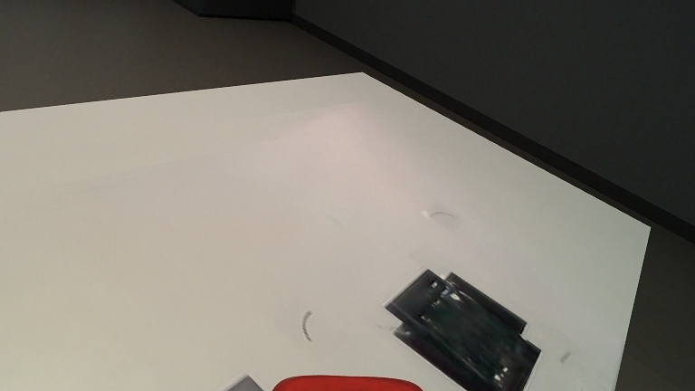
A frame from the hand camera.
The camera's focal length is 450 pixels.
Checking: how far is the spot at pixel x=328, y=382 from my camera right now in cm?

The depth is 21.3 centimeters.

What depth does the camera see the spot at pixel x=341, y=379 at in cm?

About 21.4 centimeters.

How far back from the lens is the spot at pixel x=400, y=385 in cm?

21.2 centimeters or so.

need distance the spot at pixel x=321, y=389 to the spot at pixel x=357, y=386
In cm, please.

1.7 centimeters

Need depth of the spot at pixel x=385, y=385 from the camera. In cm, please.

About 21.2 centimeters.

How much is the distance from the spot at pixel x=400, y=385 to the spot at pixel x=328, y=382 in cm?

Around 3.4 centimeters.

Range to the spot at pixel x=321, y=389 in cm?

21.0 centimeters, roughly.

